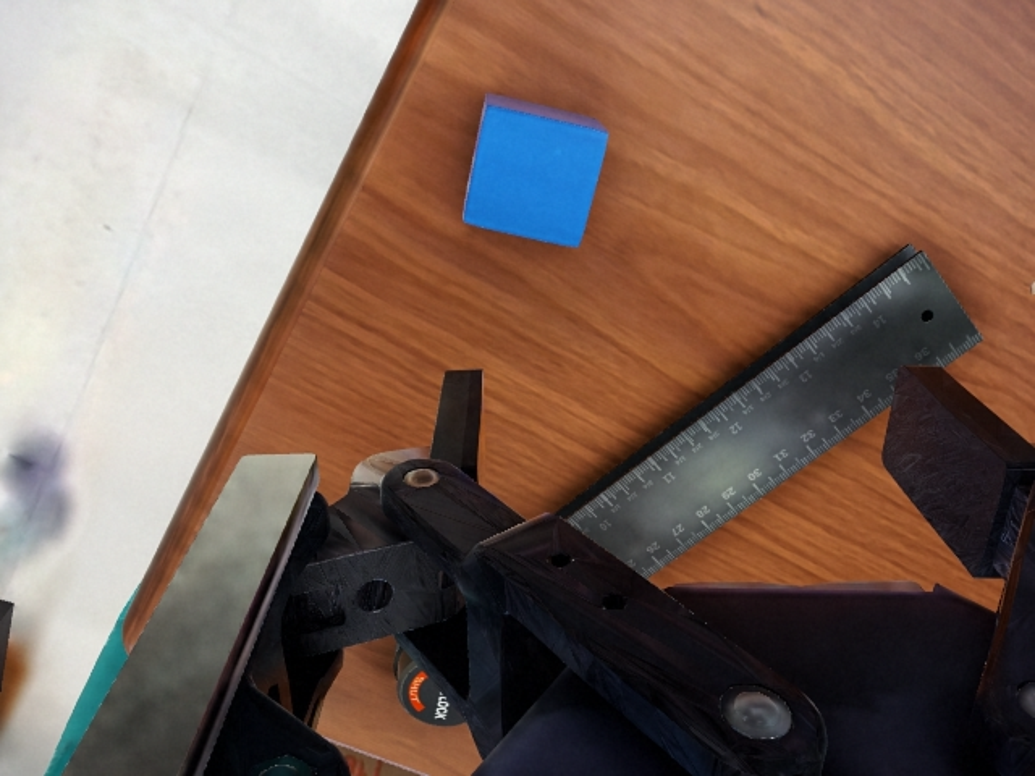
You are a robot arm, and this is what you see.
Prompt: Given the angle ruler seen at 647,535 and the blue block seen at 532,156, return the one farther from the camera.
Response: the angle ruler

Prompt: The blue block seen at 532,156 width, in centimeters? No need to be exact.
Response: 3 centimeters

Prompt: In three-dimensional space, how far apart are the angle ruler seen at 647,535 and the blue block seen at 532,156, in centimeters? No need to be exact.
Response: 13 centimeters

